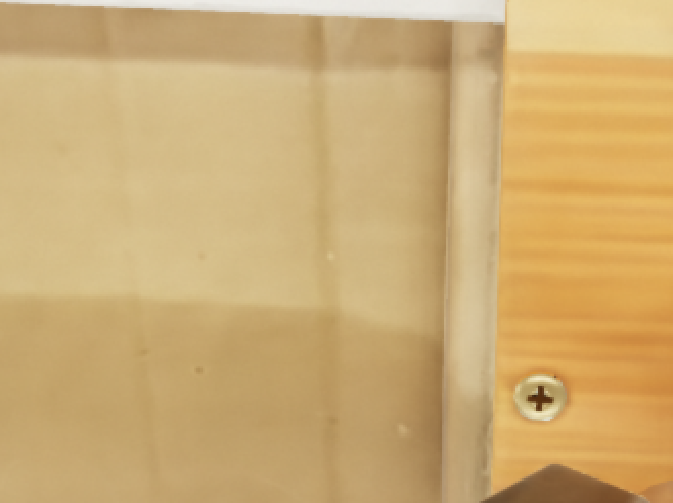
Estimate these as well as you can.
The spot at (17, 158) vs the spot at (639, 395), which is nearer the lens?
Comparing the spot at (17, 158) with the spot at (639, 395), the nearer to the camera is the spot at (639, 395).
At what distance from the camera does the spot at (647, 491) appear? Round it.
Seen from the camera, the spot at (647, 491) lies at a depth of 14 centimetres.
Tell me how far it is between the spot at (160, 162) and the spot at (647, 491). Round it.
As the crow flies, the spot at (160, 162) to the spot at (647, 491) is 16 centimetres.
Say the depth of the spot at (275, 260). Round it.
Looking through the camera, the spot at (275, 260) is about 29 centimetres away.
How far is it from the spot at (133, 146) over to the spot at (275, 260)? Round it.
The distance of the spot at (133, 146) from the spot at (275, 260) is about 3 centimetres.
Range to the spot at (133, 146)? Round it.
The photo places the spot at (133, 146) at a depth of 28 centimetres.
